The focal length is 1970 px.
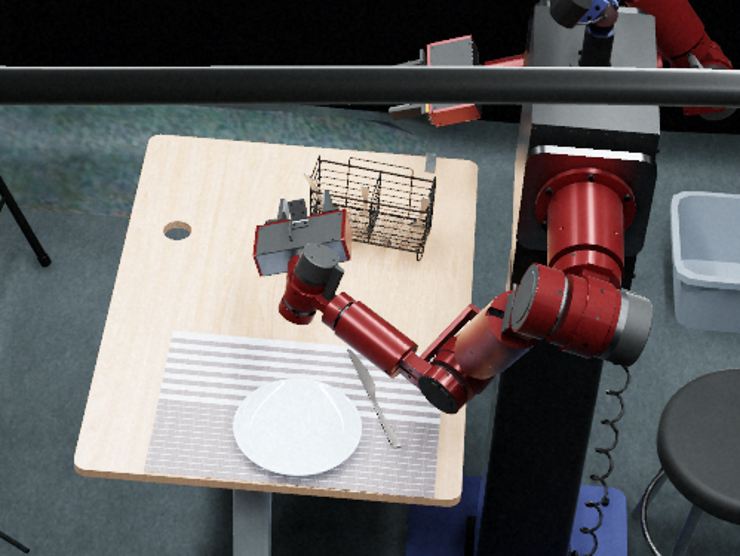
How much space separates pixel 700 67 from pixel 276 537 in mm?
1214

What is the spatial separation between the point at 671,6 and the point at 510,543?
39.26 inches

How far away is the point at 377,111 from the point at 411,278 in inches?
54.35

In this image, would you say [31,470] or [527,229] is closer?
[527,229]

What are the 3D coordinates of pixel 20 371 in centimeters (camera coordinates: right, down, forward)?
(-71.5, 19.1, 403.8)

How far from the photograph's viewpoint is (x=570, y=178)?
2.785 metres

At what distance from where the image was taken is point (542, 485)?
134.39 inches

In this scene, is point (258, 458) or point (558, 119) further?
point (258, 458)

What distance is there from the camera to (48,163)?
177.13 inches

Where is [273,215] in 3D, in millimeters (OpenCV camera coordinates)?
(-169, -109, 3461)

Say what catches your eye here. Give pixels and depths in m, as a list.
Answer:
- plate (264, 433): 3.084 m
- black wire cutlery basket (374, 212): 3.433 m
- stool (733, 436): 3.420 m

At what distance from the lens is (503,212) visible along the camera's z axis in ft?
14.607

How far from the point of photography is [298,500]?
3.828 m

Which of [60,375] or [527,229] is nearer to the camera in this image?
[527,229]

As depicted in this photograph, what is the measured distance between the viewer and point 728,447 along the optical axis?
340.3 cm

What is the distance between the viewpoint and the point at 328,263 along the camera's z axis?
9.604 feet

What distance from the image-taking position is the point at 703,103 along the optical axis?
1.257m

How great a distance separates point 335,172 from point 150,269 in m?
0.408
